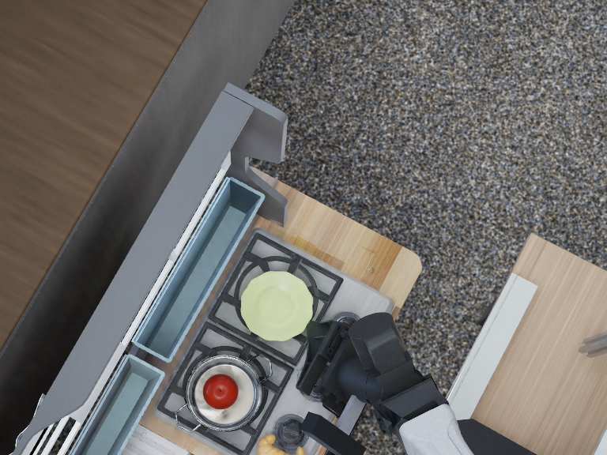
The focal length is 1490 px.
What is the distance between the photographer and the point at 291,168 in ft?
8.585

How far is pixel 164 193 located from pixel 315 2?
4.020 ft

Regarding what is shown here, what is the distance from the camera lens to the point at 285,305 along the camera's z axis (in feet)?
6.561

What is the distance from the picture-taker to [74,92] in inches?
72.74

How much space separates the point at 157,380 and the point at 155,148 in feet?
1.385

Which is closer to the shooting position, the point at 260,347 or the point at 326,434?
the point at 326,434

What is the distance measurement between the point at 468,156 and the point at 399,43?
0.240m

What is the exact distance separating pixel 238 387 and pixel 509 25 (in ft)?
3.350

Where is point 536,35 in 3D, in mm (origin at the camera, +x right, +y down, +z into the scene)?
(420, -346, 2681)

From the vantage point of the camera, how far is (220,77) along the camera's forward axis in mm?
2344

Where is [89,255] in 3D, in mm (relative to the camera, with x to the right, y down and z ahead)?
(-300, 39, 2082)

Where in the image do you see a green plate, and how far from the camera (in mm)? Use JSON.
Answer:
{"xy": [266, 304], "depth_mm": 1999}

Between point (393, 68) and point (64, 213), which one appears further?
point (393, 68)

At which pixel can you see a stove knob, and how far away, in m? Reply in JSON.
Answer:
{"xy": [286, 433], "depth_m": 1.972}

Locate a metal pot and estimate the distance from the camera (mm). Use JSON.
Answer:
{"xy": [251, 392], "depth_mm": 1976}

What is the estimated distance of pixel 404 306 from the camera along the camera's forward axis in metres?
2.575

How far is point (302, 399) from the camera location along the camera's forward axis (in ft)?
6.551

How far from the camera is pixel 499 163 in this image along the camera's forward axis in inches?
103.61

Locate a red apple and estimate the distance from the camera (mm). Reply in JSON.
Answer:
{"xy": [219, 389], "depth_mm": 1930}

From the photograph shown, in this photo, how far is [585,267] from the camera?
81.08 inches
